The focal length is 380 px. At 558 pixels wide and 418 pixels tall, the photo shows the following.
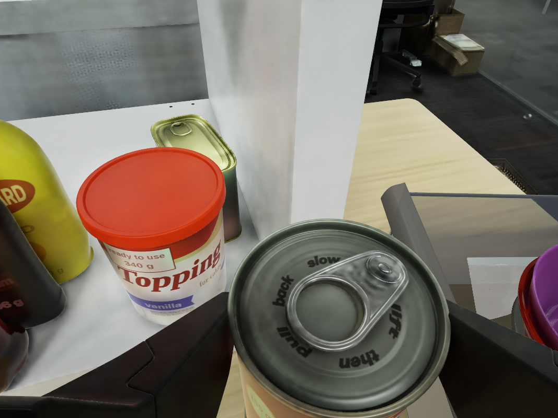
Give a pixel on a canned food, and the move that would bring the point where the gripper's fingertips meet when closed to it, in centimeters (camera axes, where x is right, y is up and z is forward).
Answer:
[337, 343], offset (0.0, -0.1, -2.1)

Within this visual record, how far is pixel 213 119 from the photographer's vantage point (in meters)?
0.540

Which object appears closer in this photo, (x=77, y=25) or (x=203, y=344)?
(x=203, y=344)

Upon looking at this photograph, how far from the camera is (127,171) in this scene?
0.270 metres

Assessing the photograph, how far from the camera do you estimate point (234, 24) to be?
292 mm

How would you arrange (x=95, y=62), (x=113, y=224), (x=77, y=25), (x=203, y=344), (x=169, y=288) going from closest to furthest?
(x=203, y=344)
(x=113, y=224)
(x=169, y=288)
(x=77, y=25)
(x=95, y=62)

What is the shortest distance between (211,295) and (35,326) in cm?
13.9

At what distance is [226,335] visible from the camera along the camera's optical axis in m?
0.091

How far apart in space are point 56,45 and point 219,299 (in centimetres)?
73.0

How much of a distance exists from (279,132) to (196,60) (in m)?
0.574

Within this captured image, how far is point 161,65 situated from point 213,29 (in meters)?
0.355

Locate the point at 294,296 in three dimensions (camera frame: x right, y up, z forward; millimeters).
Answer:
(4, -22, 96)

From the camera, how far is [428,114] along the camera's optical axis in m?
0.641

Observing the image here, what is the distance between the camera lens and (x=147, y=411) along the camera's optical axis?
0.054 m

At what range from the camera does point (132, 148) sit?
0.485 metres

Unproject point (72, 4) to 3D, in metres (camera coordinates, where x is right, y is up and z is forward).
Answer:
(-0.331, 0.329, 0.626)

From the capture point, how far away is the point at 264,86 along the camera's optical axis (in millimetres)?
236

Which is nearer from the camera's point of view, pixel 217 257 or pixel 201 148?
pixel 217 257
